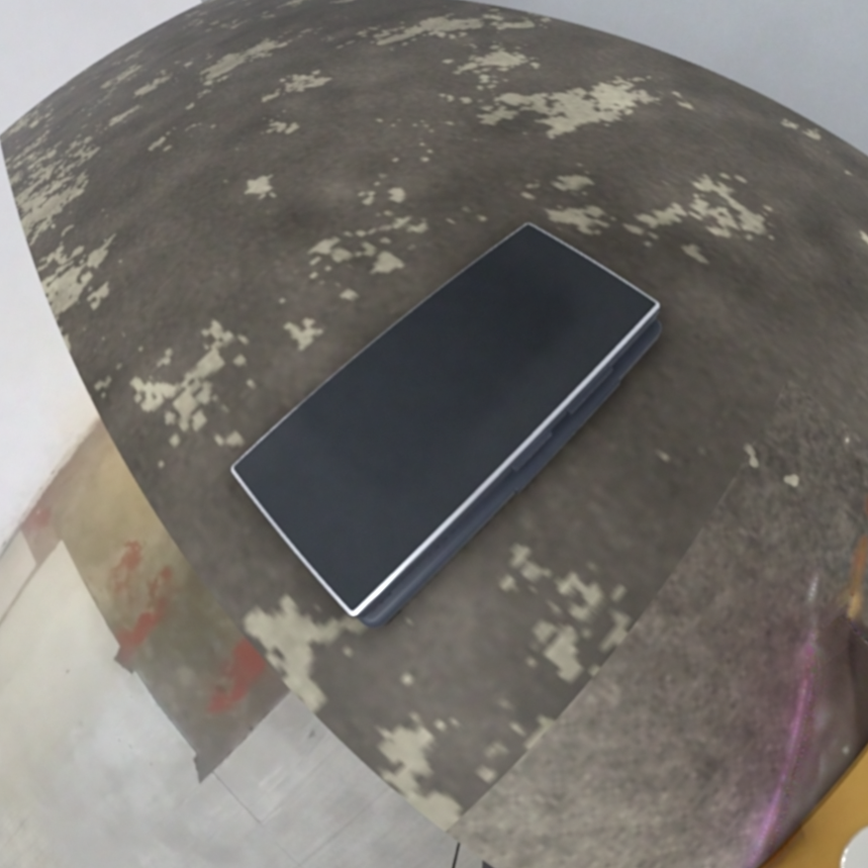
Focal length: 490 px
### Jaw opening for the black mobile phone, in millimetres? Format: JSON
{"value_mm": 80}

